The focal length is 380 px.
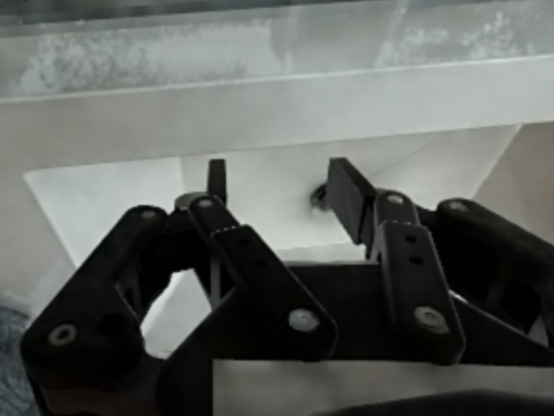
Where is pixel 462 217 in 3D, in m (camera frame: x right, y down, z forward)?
(0.055, 0.001, 0.127)

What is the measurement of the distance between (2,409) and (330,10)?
0.415 metres

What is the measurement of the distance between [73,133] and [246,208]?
0.993 ft

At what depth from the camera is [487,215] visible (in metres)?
0.129

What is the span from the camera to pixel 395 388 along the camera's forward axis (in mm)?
74

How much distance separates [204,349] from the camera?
0.076 m

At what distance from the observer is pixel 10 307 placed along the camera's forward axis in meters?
0.314

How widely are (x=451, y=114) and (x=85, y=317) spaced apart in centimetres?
23.3

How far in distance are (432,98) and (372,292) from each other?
0.555 ft

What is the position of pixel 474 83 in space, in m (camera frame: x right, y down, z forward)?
(0.107, -0.072, 0.227)

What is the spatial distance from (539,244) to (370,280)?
0.166 ft

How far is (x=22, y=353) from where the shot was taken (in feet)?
0.229

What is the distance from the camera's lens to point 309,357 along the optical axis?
75 millimetres

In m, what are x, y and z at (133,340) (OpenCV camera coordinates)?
(-0.030, 0.026, 0.075)

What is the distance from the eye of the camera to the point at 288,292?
84mm

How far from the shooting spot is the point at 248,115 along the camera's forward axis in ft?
0.678

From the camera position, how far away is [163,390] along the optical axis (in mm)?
69
